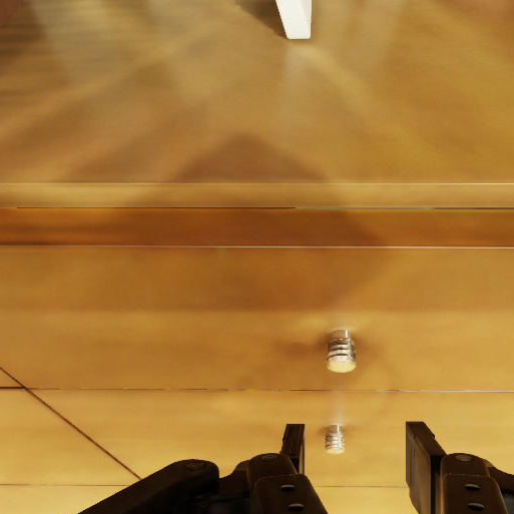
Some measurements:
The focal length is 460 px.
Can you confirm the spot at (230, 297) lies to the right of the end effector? nope
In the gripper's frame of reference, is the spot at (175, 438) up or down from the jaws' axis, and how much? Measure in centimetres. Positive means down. 4.4
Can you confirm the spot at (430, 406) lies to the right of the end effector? yep
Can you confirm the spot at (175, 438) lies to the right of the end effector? nope
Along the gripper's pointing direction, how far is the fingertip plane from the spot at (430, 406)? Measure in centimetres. 10.9
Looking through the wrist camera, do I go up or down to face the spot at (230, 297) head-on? up
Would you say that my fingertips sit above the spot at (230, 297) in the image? nope
